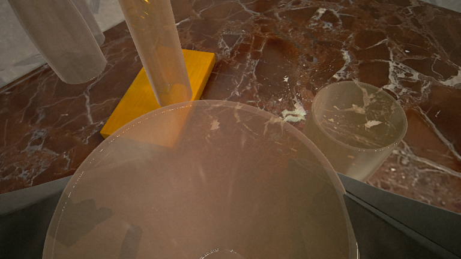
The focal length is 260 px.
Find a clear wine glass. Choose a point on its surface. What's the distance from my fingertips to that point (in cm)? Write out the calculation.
Where the fingertips would meet: at (216, 181), depth ≈ 7.7 cm
Clear wine glass: at (62, 48), depth ≈ 25.2 cm
Ahead = object depth − fingertip depth = 25.2 − 7.7 = 17.5 cm
Right of the fingertips ≈ -15.7 cm
Down from the fingertips ≈ -9.2 cm
Straight-line distance = √(ahead² + right² + down²) = √(17.5² + (-15.7)² + (-9.2)²) = 25.2 cm
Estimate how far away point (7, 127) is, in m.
0.436
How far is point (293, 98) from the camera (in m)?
0.443
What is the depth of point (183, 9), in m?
0.619
